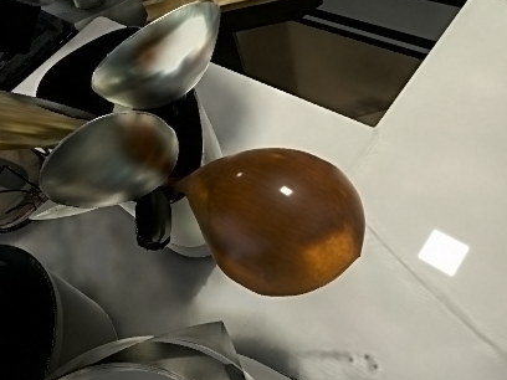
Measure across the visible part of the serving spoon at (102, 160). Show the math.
True size ~ 7.2 cm
Opposite edges: (38, 177), (178, 142)
Size in pixels = sqrt((178 - 38)**2 + (177 - 142)**2) = 144 px
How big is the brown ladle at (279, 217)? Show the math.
True size ~ 7.5 cm
Opposite edges: (232, 155), (330, 283)
Size in pixels = sqrt((330 - 232)**2 + (283 - 155)**2) = 161 px
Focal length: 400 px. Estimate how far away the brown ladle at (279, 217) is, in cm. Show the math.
Depth = focal length * true size / size in pixels = 400 * 7.5 / 161 = 18.6 cm
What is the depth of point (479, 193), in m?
0.355
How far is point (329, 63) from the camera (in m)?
1.738
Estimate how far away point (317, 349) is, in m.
0.320
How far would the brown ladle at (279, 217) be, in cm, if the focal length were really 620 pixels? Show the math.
Depth = focal length * true size / size in pixels = 620 * 7.5 / 161 = 28.9 cm
